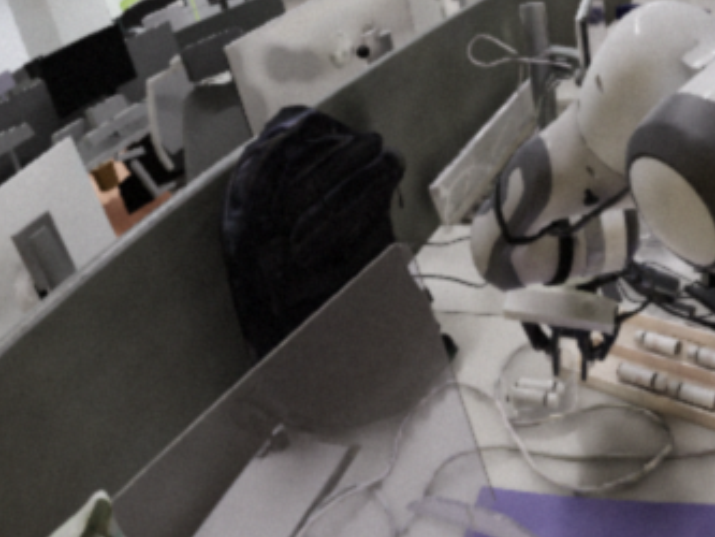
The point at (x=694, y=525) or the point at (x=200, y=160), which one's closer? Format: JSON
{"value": "point at (x=694, y=525)"}
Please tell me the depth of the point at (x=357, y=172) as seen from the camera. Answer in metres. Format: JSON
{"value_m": 1.01}
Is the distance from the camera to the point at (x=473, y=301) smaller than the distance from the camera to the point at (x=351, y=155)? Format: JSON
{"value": false}
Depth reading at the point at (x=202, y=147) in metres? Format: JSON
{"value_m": 2.61}
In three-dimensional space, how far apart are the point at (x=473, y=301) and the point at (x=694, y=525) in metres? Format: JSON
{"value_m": 0.65}
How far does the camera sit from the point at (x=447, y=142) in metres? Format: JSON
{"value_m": 1.76}
